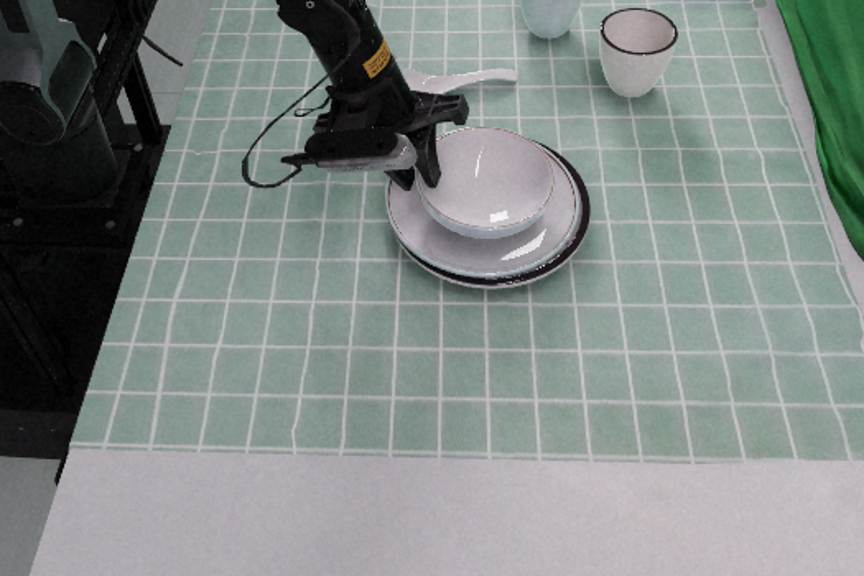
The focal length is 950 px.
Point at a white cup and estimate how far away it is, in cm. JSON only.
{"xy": [639, 38], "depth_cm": 100.4}
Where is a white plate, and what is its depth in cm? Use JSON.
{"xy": [583, 213], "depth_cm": 87.1}
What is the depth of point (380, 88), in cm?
77.7
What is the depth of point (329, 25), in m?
0.74
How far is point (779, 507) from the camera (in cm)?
70.0
